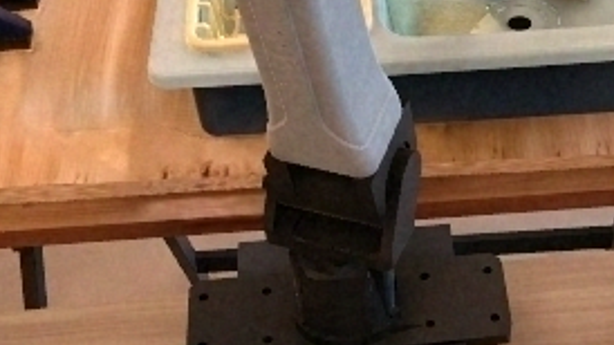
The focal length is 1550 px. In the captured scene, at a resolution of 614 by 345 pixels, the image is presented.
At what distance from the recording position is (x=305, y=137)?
84.5 centimetres

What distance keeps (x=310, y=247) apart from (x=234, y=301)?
9.2cm

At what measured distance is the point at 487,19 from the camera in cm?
117.1

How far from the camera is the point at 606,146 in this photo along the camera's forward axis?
1.103 metres

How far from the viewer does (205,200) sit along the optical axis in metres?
1.121

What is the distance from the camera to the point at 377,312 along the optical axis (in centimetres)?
93.7

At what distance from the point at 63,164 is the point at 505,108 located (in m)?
0.324

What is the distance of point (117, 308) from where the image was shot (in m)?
1.074

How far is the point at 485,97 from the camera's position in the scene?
3.645ft

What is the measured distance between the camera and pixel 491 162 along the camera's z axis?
1106mm

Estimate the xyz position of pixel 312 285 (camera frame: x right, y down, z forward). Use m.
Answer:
(0.003, 0.067, 0.916)

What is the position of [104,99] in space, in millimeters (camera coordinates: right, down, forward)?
(-154, -55, 1194)

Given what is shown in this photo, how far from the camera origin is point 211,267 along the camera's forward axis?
190.5cm

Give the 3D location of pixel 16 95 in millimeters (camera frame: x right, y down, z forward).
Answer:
(-222, -59, 1207)
